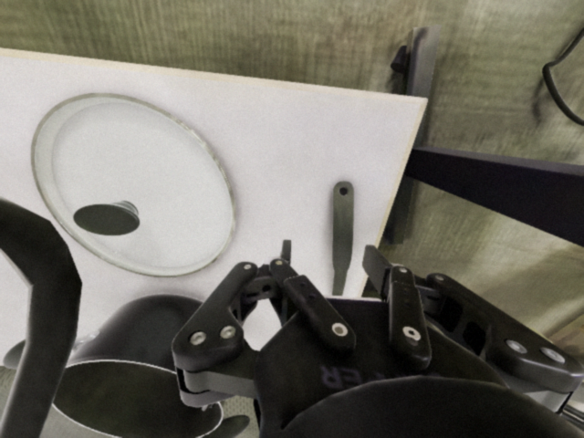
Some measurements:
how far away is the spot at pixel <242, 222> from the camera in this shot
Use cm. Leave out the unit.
26.4
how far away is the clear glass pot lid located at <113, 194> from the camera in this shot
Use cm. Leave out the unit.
20.9
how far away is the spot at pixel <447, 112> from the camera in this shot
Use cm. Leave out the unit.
59.8
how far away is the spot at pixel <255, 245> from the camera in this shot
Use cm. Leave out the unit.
28.0
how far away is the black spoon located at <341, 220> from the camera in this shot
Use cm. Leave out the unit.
24.1
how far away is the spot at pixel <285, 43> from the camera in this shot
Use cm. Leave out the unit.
52.4
